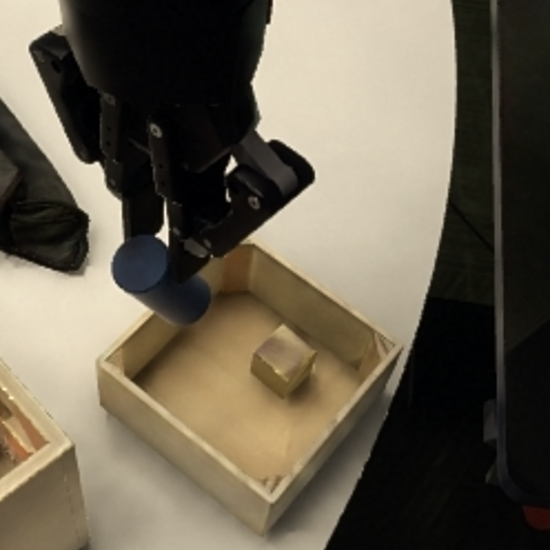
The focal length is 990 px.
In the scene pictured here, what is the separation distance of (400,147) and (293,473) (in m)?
0.311

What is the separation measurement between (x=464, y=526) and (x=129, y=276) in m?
1.047

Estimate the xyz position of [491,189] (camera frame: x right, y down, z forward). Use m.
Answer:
(0.368, -0.146, 1.708)

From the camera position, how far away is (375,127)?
0.774 metres

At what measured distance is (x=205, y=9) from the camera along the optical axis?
31.6 cm

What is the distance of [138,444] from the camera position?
61.5 centimetres

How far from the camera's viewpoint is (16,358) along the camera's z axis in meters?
0.637

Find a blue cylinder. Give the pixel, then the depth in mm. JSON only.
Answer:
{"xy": [143, 265], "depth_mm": 450}

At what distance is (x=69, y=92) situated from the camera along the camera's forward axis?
1.366ft

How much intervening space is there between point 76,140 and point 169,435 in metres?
0.212

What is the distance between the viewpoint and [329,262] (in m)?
0.702

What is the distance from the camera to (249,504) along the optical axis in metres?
0.563

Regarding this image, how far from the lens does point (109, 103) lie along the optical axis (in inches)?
15.12

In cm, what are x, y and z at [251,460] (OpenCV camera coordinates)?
(-1.4, 11.4, 61.2)
